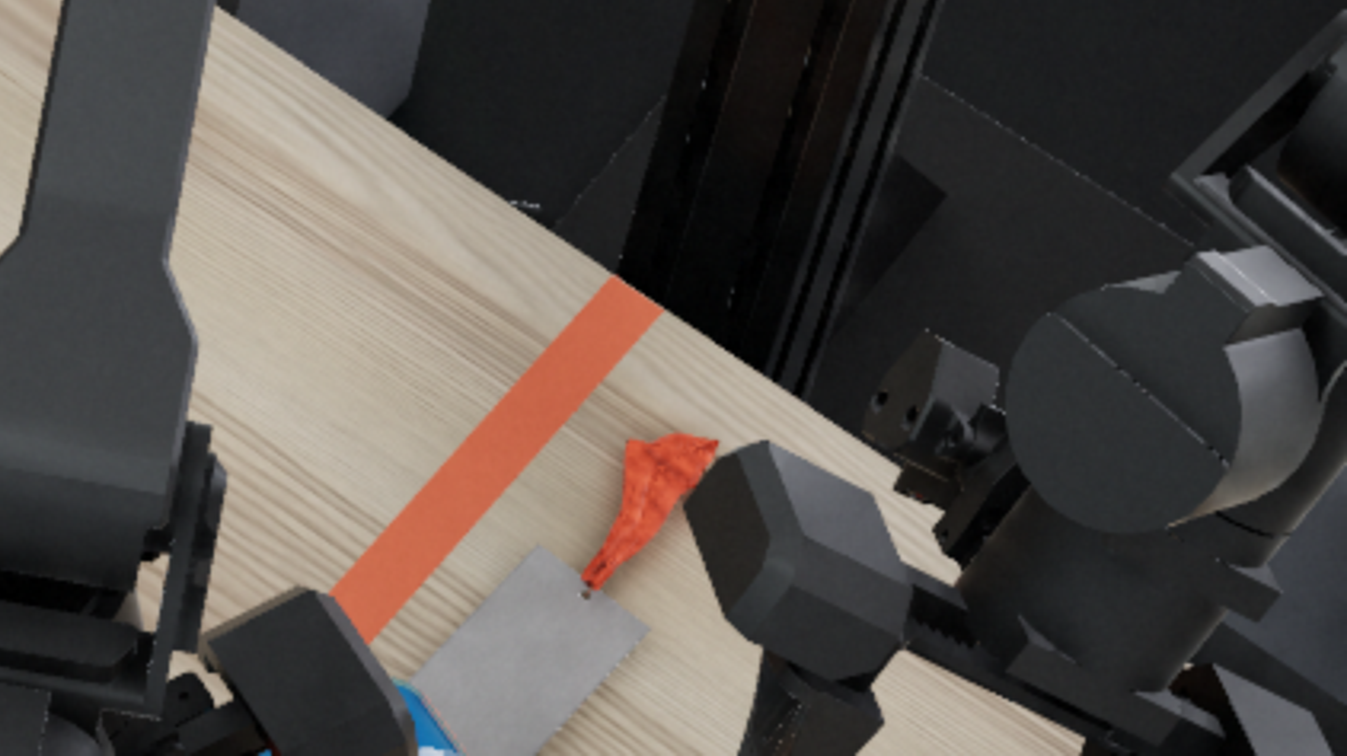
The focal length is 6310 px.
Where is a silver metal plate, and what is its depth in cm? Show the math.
Pixel: (477, 681)
Opposite edges: (537, 545), (641, 640)
Apparent size = √((641 − 537)² + (640 − 545)²) = 141 px
True size ≈ 4.3 cm
Distance = focal length × true size / apparent size = 6310 × 4.3 / 141 = 192.4 cm
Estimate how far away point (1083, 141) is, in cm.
232.1
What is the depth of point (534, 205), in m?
2.263
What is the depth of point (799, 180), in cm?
199.4
